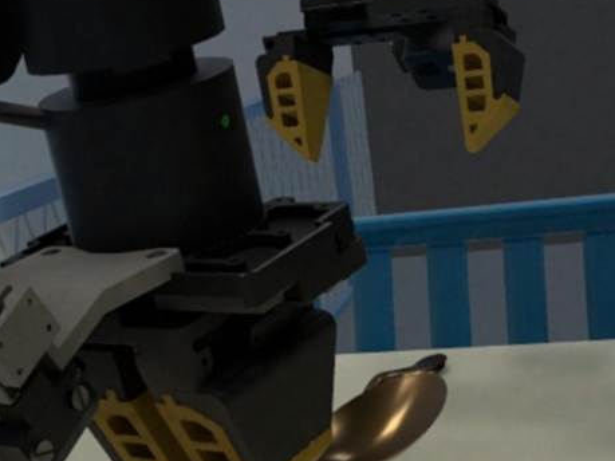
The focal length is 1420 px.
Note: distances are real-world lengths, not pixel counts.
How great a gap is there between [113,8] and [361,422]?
215 millimetres

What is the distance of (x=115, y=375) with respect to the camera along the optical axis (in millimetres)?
407

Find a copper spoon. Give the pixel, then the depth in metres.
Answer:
(405, 412), 0.528 metres

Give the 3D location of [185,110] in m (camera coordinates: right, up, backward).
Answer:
(-0.033, 0.032, -0.381)

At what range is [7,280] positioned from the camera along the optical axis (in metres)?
0.384

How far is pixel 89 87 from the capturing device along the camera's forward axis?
38.7 centimetres

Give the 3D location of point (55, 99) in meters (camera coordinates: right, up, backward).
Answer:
(-0.072, 0.037, -0.403)

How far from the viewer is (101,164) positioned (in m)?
0.383

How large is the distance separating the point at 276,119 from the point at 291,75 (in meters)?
0.029

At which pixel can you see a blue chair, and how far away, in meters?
(599,245), 1.121 meters

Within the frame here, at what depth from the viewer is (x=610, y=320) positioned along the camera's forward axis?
111.0 centimetres

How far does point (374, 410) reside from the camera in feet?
1.741

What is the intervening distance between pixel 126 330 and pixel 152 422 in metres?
0.039

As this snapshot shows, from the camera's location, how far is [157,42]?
0.374m

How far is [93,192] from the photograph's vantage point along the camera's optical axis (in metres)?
0.387
